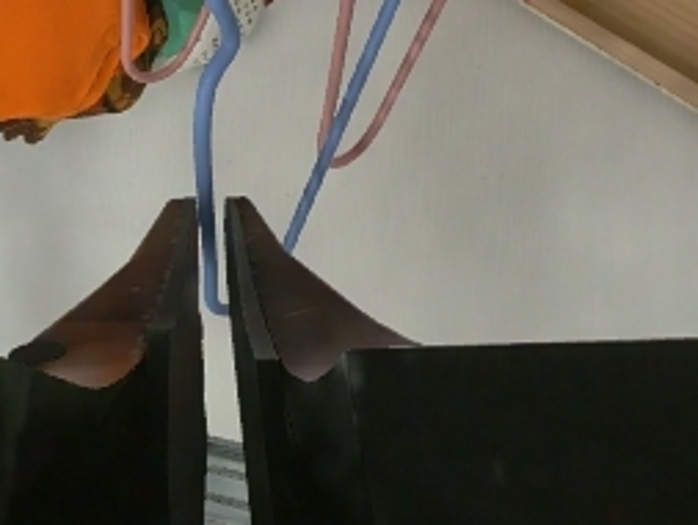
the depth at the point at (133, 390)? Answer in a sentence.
Relative to the camera, the point at (133, 390) sits at a depth of 66 millimeters.
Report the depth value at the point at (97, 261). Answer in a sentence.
The z-distance from the camera to the point at (97, 261) is 753 millimeters.
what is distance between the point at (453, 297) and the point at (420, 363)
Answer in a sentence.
As the crow flies, the point at (453, 297) to the point at (420, 363) is 553 millimeters.
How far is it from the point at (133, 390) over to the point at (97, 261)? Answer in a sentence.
The straight-line distance between the point at (133, 390) and the point at (97, 261) is 733 millimeters.
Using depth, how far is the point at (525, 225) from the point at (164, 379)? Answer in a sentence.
The distance from the point at (525, 225) to the point at (164, 379) is 505 millimeters.
